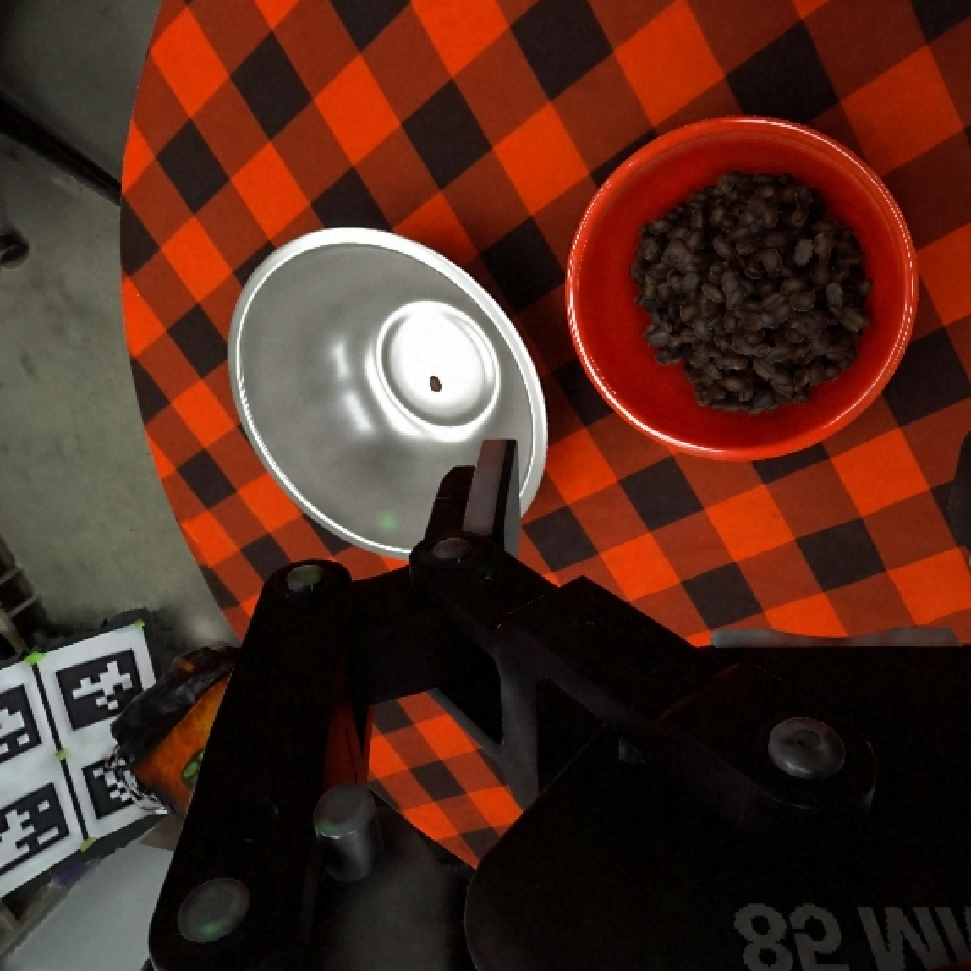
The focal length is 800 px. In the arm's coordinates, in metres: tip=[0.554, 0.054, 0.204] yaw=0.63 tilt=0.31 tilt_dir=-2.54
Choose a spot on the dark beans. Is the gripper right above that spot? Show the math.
Dark beans: pixel (691, 237)
Where the gripper would land: (800, 229)
Offset right in the picture ≈ -0.051 m
Offset up in the picture ≈ -0.004 m
Picture right, in the arm's axes = (cos(yaw), sin(yaw)) = (cos(0.63), sin(0.63)) = (0.808, 0.589)
Picture up, in the arm's axes = (-sin(yaw), cos(yaw)) = (-0.589, 0.808)
Move = offset right × picture right + offset up × picture up = -0.051 × (0.808, 0.589) + (-0.004) × (-0.589, 0.808) = (-0.039, -0.033) m
Target = tip + move = (0.554, 0.054) + (-0.039, -0.033) = (0.515, 0.021) m
Distance to move = √((-0.039)² + (-0.033)²) = 0.051 m
Lined up (within 0.02 m)? 0.051 ≥ 0.02, so no
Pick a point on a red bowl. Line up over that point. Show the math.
Red bowl: pixel (691, 153)
Where the gripper would land: (800, 229)
Offset right in the picture ≈ -0.051 m
Offset up in the picture ≈ 0.035 m
Picture right, in the arm's axes = (cos(yaw), sin(yaw)) = (cos(0.63), sin(0.63)) = (0.808, 0.589)
Picture up, in the arm's axes = (-sin(yaw), cos(yaw)) = (-0.589, 0.808)
Move = offset right × picture right + offset up × picture up = -0.051 × (0.808, 0.589) + 0.035 × (-0.589, 0.808) = (-0.062, -0.002) m
Target = tip + move = (0.554, 0.054) + (-0.062, -0.002) = (0.492, 0.052) m
Distance to move = √((-0.062)² + (-0.002)²) = 0.062 m
Lined up to begin with (within 0.02 m)? 0.062 ≥ 0.02, so no
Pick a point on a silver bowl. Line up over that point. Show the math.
Silver bowl: pixel (334, 312)
Where the gripper would land: (800, 229)
Offset right in the picture ≈ -0.269 m
Offset up in the picture ≈ -0.056 m
Picture right, in the arm's axes = (cos(yaw), sin(yaw)) = (cos(0.63), sin(0.63)) = (0.808, 0.589)
Picture up, in the arm's axes = (-sin(yaw), cos(yaw)) = (-0.589, 0.808)
Move = offset right × picture right + offset up × picture up = -0.269 × (0.808, 0.589) + (-0.056) × (-0.589, 0.808) = (-0.184, -0.204) m
Target = tip + move = (0.554, 0.054) + (-0.184, -0.204) = (0.370, -0.150) m
Distance to move = √((-0.184)² + (-0.204)²) = 0.275 m
Lined up to begin with (within 0.02 m)? 0.275 ≥ 0.02, so no
